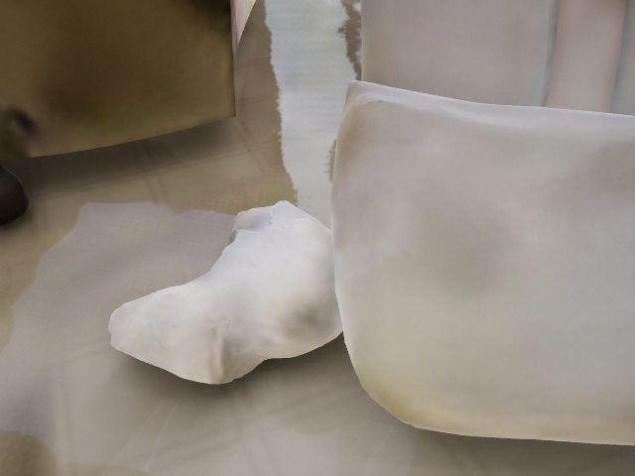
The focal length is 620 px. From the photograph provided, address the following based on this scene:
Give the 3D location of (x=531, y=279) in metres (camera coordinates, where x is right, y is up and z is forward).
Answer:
(0.035, -0.007, 0.103)

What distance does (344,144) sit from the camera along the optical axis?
0.487 feet

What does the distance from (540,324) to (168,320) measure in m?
0.079

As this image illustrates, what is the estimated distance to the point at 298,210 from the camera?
163 millimetres

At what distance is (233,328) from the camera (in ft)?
0.475

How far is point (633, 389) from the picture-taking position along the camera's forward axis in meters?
0.096

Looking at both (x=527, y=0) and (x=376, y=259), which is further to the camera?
(x=527, y=0)

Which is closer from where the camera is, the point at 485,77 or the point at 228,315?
the point at 228,315

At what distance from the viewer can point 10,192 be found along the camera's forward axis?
20.6 centimetres

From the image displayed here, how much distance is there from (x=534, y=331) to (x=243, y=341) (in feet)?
0.231

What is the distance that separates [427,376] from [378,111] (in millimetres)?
69

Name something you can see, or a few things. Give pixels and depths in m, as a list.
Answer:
- crumpled white tissue [292,270]: 0.144 m

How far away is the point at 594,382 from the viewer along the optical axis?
3.80 inches

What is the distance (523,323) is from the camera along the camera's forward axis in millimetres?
98

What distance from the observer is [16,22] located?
0.620ft

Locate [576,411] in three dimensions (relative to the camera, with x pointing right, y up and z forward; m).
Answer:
(0.041, -0.027, 0.098)

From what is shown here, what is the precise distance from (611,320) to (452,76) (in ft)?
0.407

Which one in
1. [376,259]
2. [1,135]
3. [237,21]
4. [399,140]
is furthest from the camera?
[237,21]
